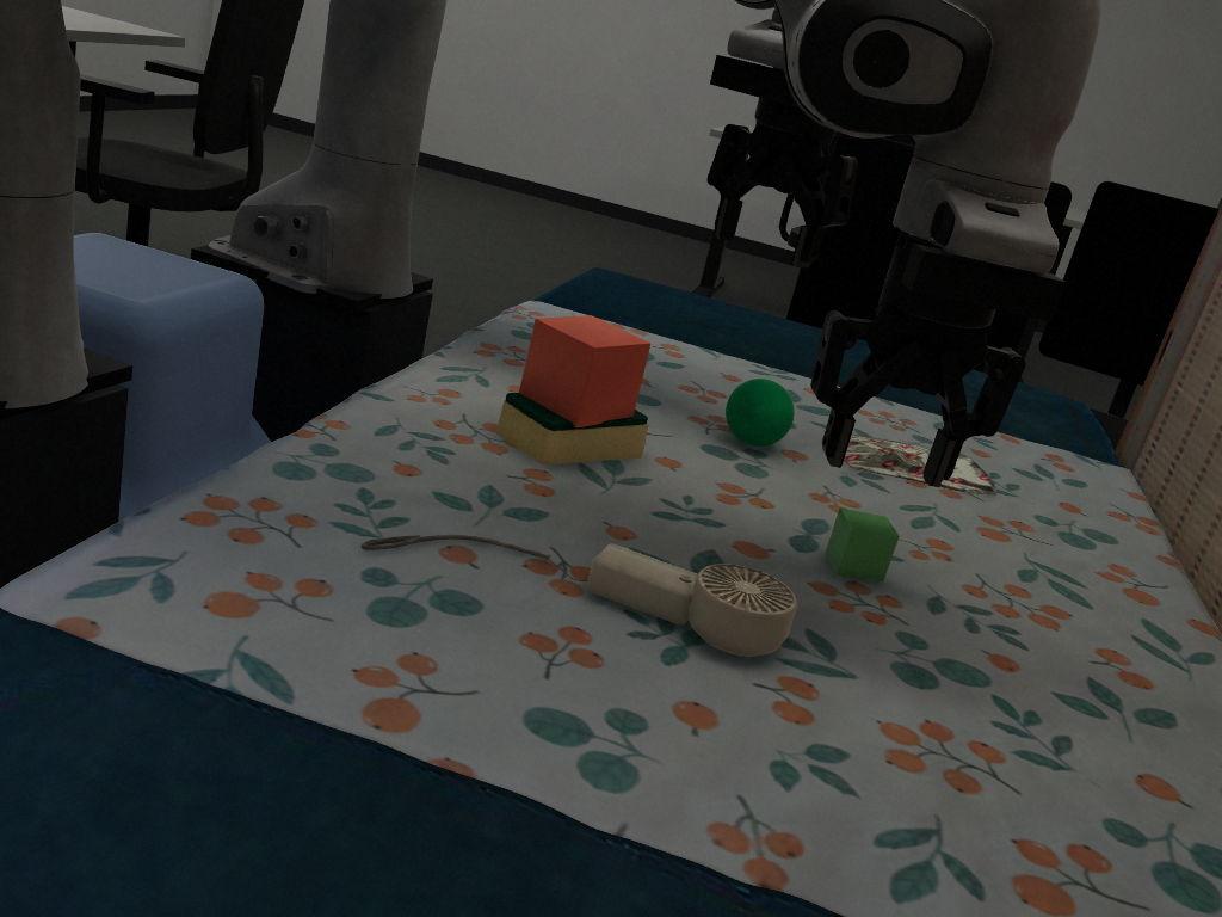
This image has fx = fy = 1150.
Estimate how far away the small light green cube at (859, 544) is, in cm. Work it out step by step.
Actual size ≈ 4.9 cm
Edges: (830, 536), (892, 555)
Apparent size = √((892 − 830)² + (555 − 536)²) = 65 px
Depth = focal length × actual size / apparent size = 1150 × 4.9 / 65 = 86.7 cm
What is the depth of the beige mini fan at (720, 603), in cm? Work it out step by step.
Actual size ≈ 12.8 cm
Edges: (592, 561), (791, 627)
Apparent size = √((791 − 592)² + (627 − 561)²) = 210 px
Depth = focal length × actual size / apparent size = 1150 × 12.8 / 210 = 70.1 cm
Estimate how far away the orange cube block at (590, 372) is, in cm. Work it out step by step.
Actual size ≈ 9.5 cm
Edges: (527, 357), (640, 385)
Apparent size = √((640 − 527)² + (385 − 357)²) = 116 px
Depth = focal length × actual size / apparent size = 1150 × 9.5 / 116 = 94.2 cm
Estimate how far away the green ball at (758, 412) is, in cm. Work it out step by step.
Actual size ≈ 6.2 cm
Edges: (725, 412), (794, 412)
Apparent size = 794 − 725 = 69 px
Depth = focal length × actual size / apparent size = 1150 × 6.2 / 69 = 103.3 cm
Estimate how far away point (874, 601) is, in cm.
81.0
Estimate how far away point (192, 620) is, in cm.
60.1
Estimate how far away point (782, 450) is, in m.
1.072
